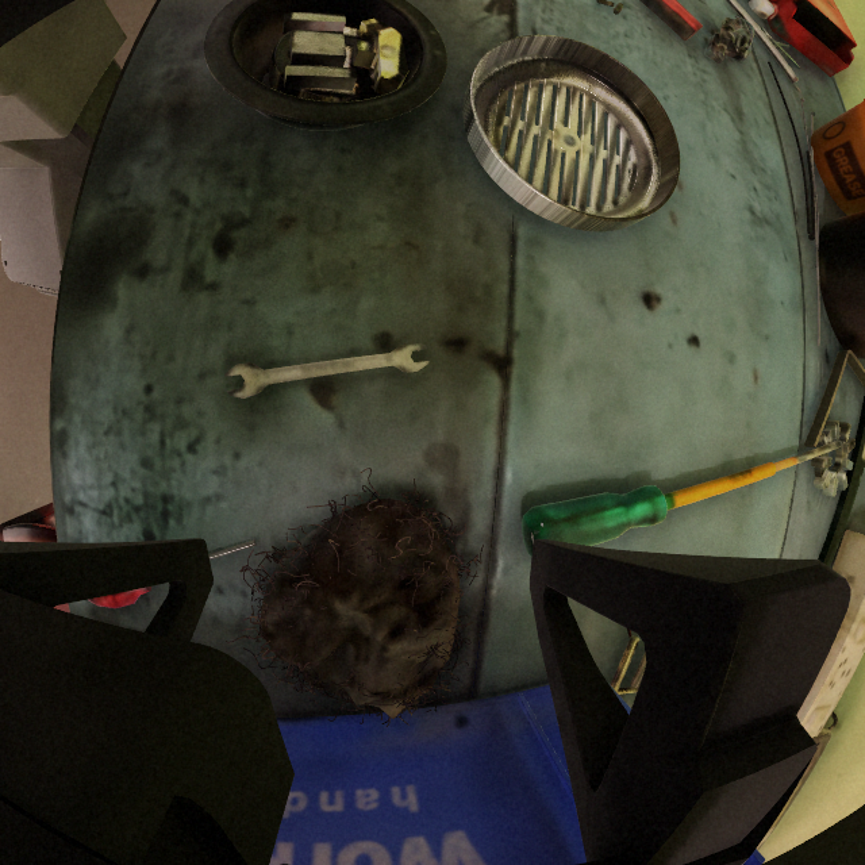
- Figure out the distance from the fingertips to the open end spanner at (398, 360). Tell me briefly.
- Distance is 4.1 in.
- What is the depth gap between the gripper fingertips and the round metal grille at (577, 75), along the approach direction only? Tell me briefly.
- Approximately 4.8 in.
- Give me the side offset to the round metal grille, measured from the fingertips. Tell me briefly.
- Approximately 4.0 in to the right.
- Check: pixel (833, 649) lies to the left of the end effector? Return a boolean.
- false
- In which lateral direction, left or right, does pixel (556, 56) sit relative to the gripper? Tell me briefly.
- I'm going with right.
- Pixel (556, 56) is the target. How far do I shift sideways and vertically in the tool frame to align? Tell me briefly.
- You'd move 3.5 in to the right and 8.9 in up.
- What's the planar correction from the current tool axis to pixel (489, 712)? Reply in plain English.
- 1.9 in to the right and 5.0 in down to line up with pixel (489, 712).
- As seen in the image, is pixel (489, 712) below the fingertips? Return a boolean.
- True.
